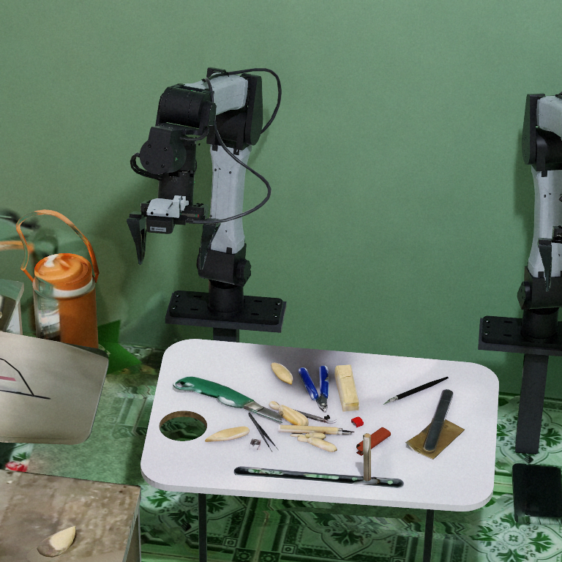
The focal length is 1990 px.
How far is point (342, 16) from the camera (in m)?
3.431
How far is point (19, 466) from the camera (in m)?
3.626
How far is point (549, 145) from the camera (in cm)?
333.0
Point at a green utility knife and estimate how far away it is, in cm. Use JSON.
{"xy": [218, 393], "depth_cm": 338.1}
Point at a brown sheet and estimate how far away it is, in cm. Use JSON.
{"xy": [447, 432], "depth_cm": 331.8}
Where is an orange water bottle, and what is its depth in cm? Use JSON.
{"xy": [79, 310], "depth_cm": 367.8}
